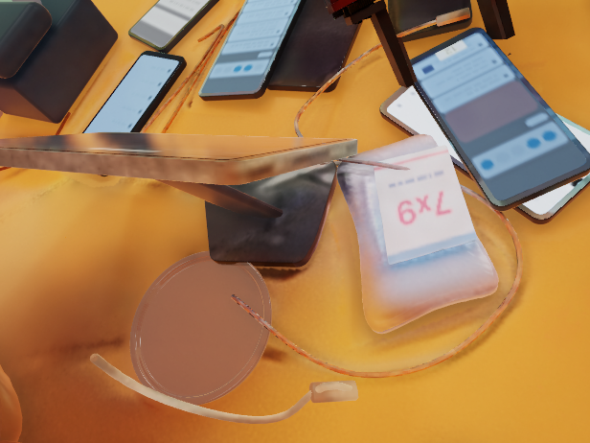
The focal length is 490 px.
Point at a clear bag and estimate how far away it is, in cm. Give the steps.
Pixel: (434, 236)
Edge pixels: (359, 248), (467, 208)
Span in pixels = √((467 - 359)² + (248 - 208)²) = 115 px
Physical span ≈ 7.9 cm
Depth = focal length × physical span / span in pixels = 490 × 7.9 / 115 = 33.7 cm
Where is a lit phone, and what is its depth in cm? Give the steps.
Pixel: (465, 82)
Edge pixels: (452, 147), (537, 92)
Span in pixels = √((537 - 452)² + (147 - 92)²) = 101 px
Physical span ≈ 7.2 cm
Depth = focal length × physical span / span in pixels = 490 × 7.2 / 101 = 34.9 cm
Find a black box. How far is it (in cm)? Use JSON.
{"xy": [5, 54], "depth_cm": 52.6}
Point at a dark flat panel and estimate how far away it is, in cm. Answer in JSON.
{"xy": [274, 181], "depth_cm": 42.8}
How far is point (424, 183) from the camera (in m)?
0.358
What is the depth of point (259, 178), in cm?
24.0
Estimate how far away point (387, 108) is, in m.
0.421
